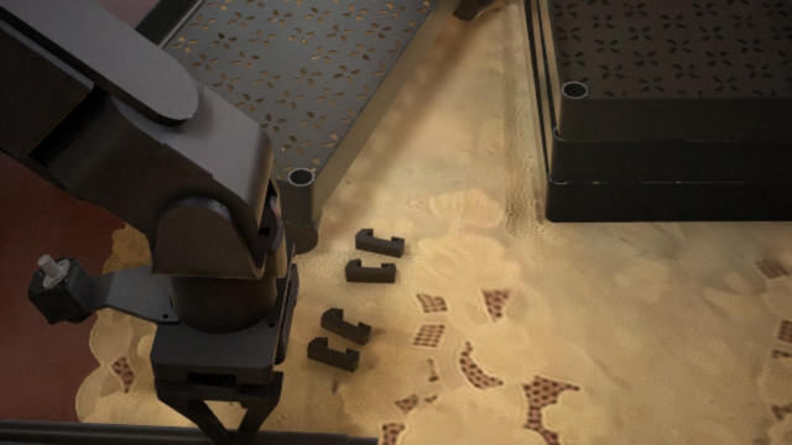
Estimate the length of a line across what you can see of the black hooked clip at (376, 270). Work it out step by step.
True size ≈ 3.4 cm
Edge pixels: (344, 270), (397, 271)
Apparent size = sqrt((397 - 344)^2 + (271 - 270)^2) = 53 px
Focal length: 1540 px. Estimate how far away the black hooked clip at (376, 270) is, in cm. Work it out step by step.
Depth = focal length * true size / apparent size = 1540 * 3.4 / 53 = 98.8 cm
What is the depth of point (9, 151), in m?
0.739
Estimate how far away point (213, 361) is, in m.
0.803
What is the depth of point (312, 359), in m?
0.957
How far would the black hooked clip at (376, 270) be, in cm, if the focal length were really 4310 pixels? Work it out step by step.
Depth = focal length * true size / apparent size = 4310 * 3.4 / 53 = 276.5 cm
